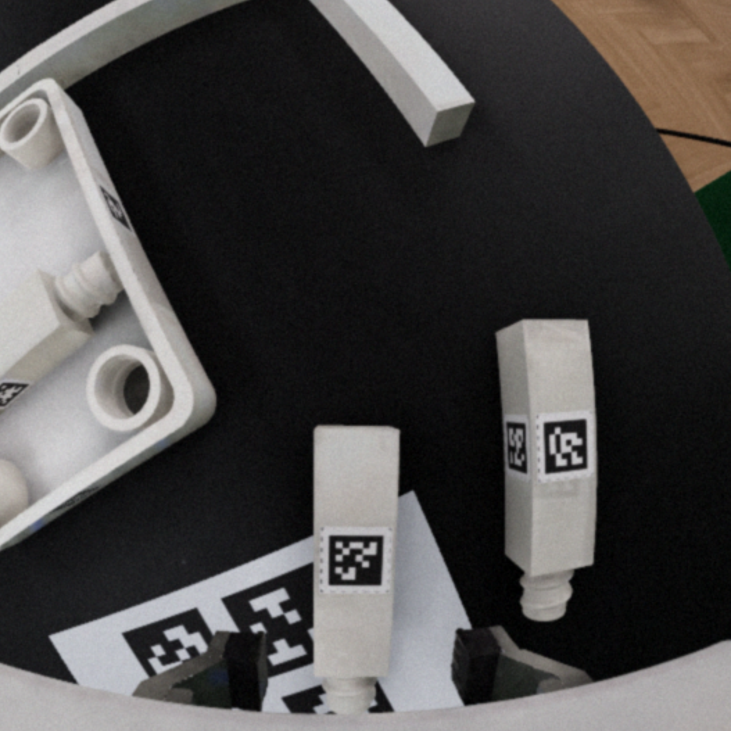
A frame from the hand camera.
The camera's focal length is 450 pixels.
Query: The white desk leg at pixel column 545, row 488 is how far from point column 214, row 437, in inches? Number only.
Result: 5
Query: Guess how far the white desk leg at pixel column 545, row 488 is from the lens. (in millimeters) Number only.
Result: 156
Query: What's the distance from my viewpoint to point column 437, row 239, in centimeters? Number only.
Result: 19
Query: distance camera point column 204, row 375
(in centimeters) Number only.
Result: 18
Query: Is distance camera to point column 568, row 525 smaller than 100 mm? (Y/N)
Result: N.
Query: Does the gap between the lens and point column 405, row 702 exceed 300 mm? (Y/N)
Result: N.
